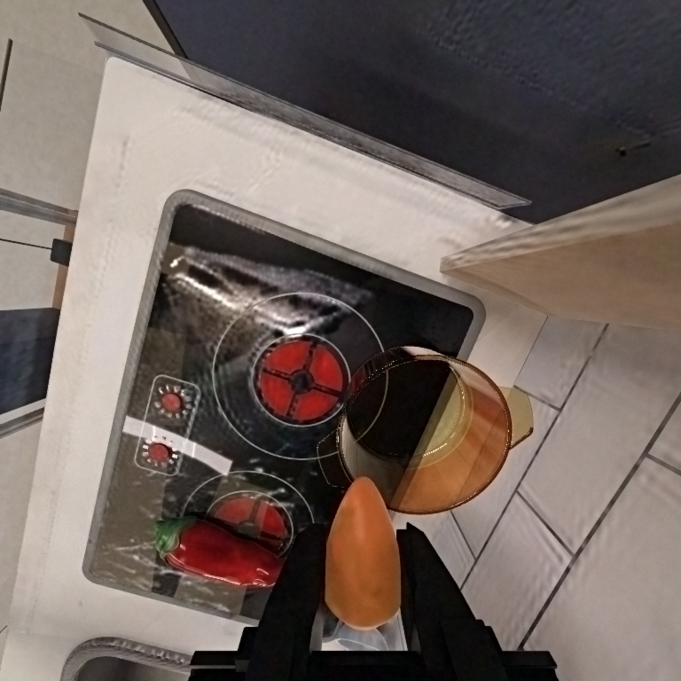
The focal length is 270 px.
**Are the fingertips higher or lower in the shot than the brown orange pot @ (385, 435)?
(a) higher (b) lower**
b

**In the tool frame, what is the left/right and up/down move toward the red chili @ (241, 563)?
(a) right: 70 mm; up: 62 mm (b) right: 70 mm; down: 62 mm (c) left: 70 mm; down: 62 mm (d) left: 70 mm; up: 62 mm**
c

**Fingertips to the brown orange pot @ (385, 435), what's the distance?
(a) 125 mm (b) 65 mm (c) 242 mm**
b

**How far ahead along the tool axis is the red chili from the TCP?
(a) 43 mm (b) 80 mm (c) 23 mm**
a

